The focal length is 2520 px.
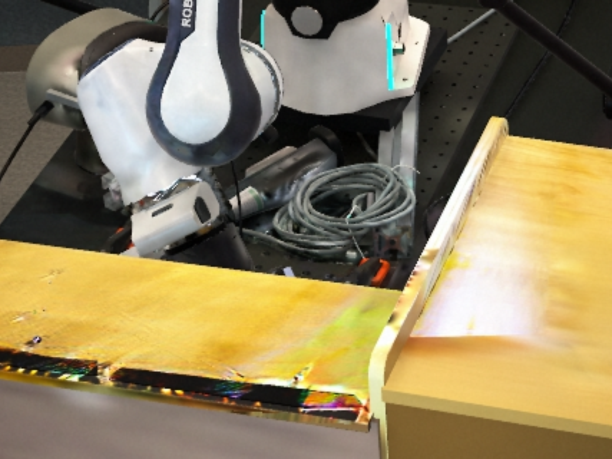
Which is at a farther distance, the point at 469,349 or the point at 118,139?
the point at 118,139

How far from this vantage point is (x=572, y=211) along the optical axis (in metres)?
2.08

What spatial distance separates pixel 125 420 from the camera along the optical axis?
6.483ft

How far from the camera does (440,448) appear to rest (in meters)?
1.90

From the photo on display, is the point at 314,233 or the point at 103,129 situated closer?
the point at 103,129

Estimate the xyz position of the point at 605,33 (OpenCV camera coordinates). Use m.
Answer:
(0.351, -0.229, 2.957)

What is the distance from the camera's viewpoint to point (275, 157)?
105.00 inches

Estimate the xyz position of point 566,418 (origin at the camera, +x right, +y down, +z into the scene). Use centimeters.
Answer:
(19.1, 13.8, 184.4)

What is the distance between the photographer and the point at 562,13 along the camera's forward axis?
3.01 m

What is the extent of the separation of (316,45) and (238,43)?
52.9cm

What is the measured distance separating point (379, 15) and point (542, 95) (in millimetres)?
257

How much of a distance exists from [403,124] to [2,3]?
899 mm

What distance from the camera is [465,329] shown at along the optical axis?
1946 millimetres

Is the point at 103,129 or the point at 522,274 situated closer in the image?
the point at 522,274

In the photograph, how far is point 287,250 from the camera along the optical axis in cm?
258.4

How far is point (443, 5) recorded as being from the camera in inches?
119.76

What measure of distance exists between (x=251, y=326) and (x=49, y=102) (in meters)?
0.72

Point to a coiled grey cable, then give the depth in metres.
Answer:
[384,180], 2.594 metres
